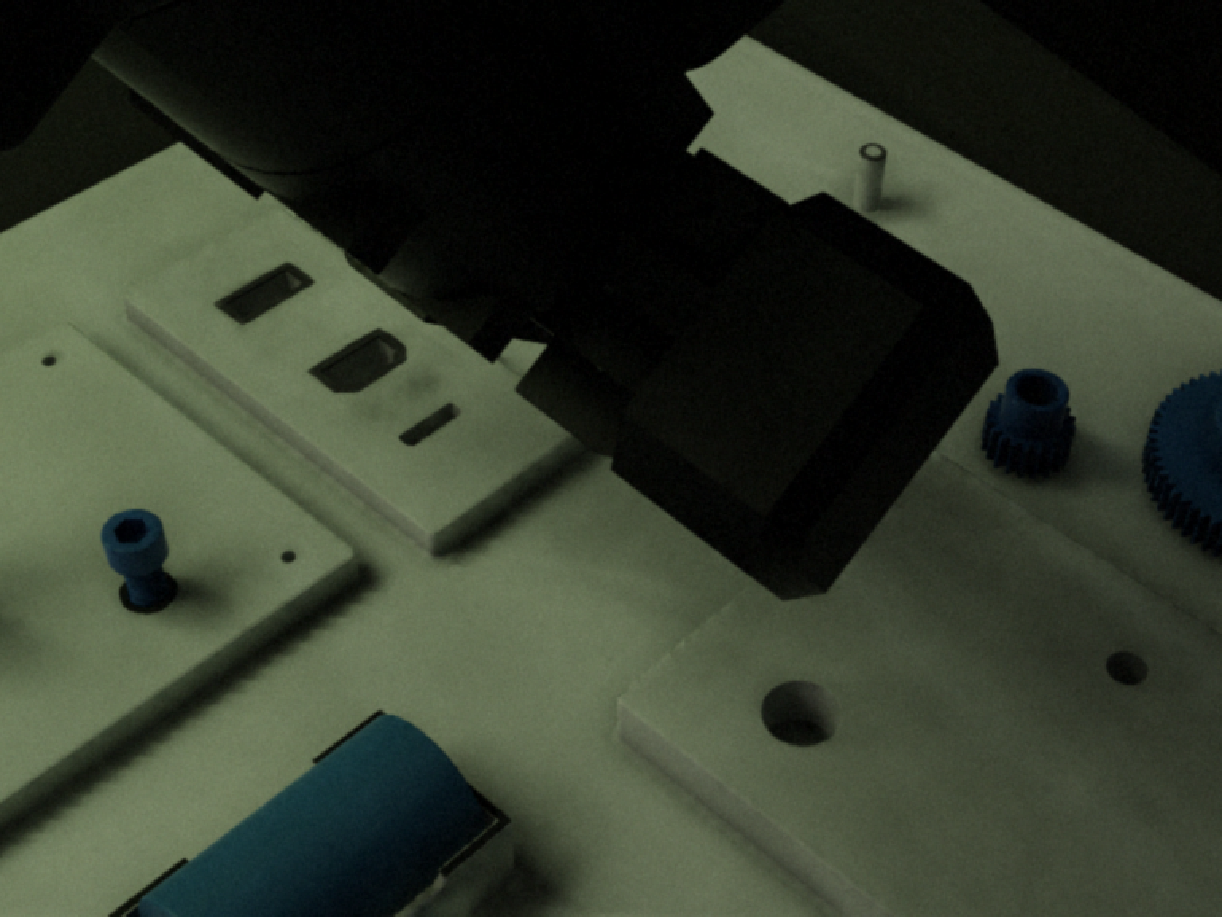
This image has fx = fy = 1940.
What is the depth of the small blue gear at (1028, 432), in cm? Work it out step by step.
True size: about 2.6 cm
Opposite edges: (1028, 369), (1028, 476)
Size in pixels = 476 - 369 = 107 px
Distance from the camera = focal length * true size / size in pixels = 1940 * 2.6 / 107 = 47.1 cm
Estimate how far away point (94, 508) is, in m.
0.44
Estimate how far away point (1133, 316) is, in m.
0.53
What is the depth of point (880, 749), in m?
0.40
